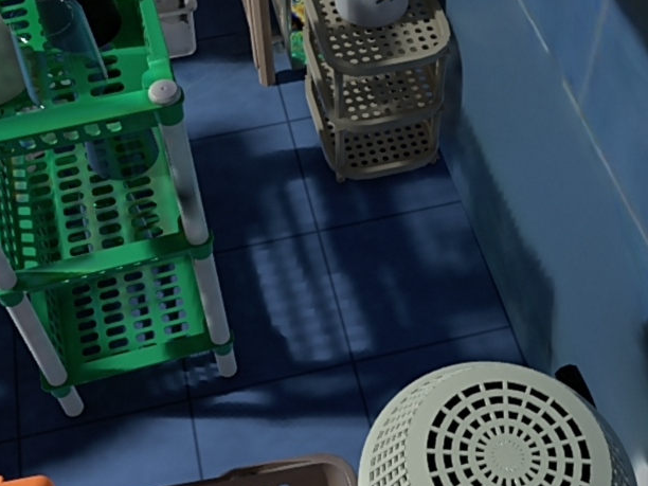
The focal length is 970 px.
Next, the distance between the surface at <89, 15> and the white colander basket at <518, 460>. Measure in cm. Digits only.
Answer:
53.9
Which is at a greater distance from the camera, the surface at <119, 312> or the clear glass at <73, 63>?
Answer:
surface at <119, 312>
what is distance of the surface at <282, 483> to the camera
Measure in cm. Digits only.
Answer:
95.8
